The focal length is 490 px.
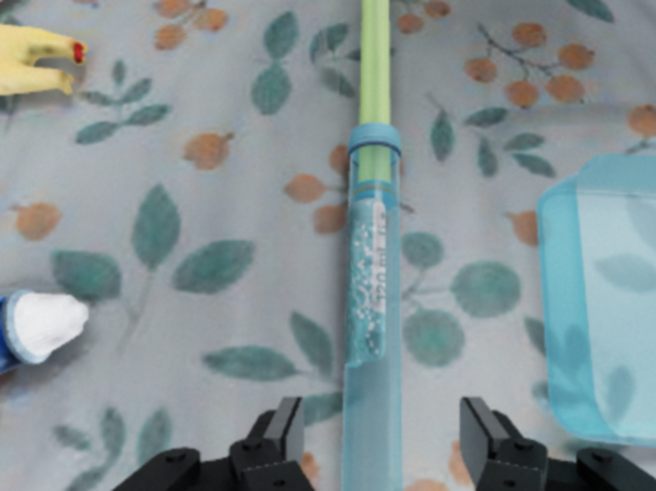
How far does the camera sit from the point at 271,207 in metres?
0.279

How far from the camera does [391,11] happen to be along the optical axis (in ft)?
1.059

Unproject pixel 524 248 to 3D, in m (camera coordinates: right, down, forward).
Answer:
(0.108, 0.001, 0.260)

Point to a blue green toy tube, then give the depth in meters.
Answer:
(381, 292), 0.227 meters

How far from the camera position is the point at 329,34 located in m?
0.319

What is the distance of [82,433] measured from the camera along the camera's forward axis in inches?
9.58

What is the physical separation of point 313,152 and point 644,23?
237 mm

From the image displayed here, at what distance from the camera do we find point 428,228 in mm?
268

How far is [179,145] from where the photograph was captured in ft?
0.973

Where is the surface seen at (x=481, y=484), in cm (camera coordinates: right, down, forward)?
(3.2, 5.0, 9.9)

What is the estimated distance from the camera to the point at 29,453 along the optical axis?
0.242 m

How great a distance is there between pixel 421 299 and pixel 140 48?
0.241 m

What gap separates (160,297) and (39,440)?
8.5 centimetres

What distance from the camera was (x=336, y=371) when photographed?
0.802 ft

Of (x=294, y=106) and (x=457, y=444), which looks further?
(x=294, y=106)

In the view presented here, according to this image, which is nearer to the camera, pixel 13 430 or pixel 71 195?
pixel 13 430

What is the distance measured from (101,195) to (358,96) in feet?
0.529

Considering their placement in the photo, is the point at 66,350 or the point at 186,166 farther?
the point at 186,166
